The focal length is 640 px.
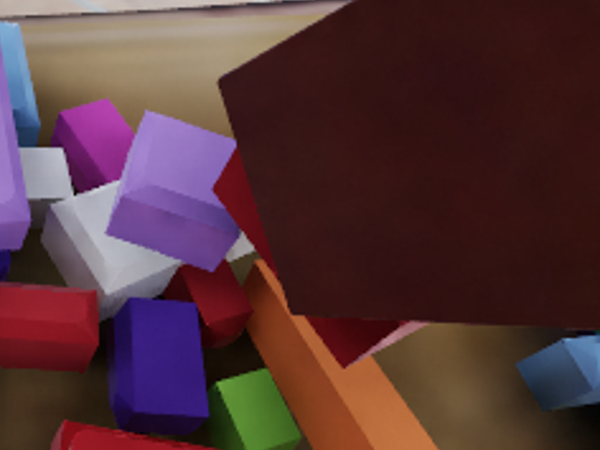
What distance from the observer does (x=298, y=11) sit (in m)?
0.192

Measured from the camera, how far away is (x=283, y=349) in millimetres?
90

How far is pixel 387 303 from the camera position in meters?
0.054

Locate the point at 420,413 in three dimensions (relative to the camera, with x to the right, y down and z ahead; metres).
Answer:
(0.015, 0.028, 0.108)

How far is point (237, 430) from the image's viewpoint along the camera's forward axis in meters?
0.082

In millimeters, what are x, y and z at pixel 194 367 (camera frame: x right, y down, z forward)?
(-15, 19, 84)

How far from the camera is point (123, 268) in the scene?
0.083m

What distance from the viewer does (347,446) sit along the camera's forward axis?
0.081 meters

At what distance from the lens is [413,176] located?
0.160ft

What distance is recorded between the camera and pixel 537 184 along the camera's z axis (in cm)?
4.3

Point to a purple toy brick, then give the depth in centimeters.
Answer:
(158, 341), 8.4 centimeters
